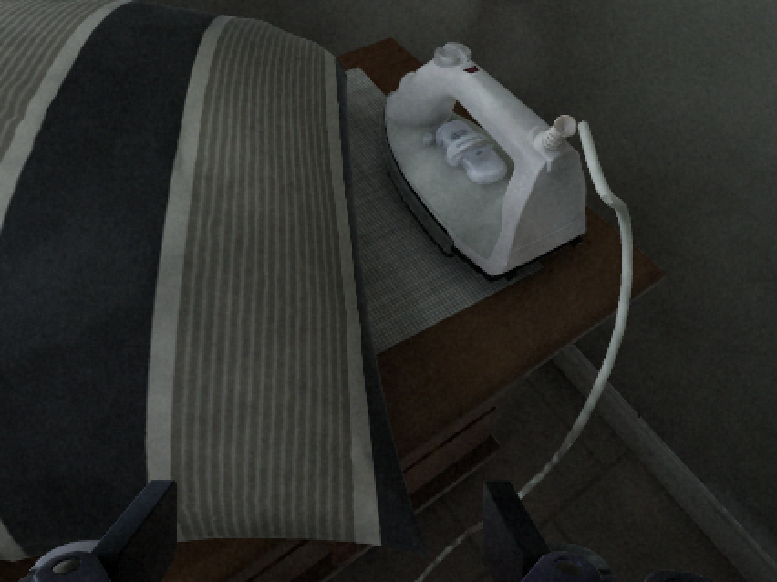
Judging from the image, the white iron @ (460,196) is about 226 millimeters long.
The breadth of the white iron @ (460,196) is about 141 millimeters.
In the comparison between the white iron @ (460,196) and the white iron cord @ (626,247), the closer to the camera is the white iron cord.
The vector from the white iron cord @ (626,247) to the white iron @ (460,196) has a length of 156 millimeters.
